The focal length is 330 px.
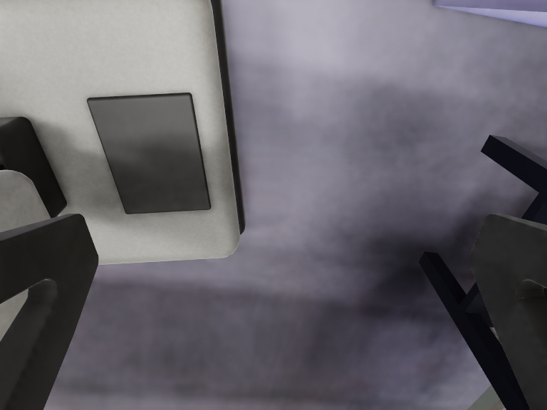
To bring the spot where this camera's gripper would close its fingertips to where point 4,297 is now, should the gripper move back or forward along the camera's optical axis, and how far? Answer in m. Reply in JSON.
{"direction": "back", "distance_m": 0.025}

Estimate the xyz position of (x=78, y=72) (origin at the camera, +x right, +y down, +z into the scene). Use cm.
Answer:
(-26.7, -18.2, 44.9)

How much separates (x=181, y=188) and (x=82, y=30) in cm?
25.1

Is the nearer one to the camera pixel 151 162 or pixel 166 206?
pixel 151 162

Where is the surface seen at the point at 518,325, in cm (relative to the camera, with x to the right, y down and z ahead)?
(4.7, 2.3, 6.3)

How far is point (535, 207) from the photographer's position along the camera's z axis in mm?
589

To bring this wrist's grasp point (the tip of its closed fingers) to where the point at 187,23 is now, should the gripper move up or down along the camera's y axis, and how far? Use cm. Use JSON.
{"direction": "up", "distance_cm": 24.2}

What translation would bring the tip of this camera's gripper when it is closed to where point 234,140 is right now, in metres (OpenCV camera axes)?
(-0.076, -0.129, 0.540)

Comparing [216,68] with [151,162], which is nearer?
[216,68]

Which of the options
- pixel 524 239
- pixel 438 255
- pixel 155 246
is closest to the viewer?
pixel 524 239

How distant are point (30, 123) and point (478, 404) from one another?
4.242 feet

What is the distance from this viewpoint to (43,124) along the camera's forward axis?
1.594ft

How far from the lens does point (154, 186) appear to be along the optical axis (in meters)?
0.541

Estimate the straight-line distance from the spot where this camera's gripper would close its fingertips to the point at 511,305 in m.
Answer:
0.048

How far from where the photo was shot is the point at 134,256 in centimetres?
63.0

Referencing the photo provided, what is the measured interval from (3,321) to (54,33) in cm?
35.6

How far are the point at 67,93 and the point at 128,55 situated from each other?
10.9 cm

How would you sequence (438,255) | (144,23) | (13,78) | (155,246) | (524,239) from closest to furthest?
1. (524,239)
2. (144,23)
3. (13,78)
4. (155,246)
5. (438,255)

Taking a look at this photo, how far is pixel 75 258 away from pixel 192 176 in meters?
0.476

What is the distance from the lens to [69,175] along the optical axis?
1.746 ft

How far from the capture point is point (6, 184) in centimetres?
29.4

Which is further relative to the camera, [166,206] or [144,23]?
[166,206]

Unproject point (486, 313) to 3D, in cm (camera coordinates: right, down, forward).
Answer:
(47.5, 24.3, 73.2)

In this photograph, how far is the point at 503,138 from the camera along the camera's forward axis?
0.715 metres

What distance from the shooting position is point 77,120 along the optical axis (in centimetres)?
48.5

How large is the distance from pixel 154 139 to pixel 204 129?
7.5cm

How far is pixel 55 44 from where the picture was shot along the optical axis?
43.0cm
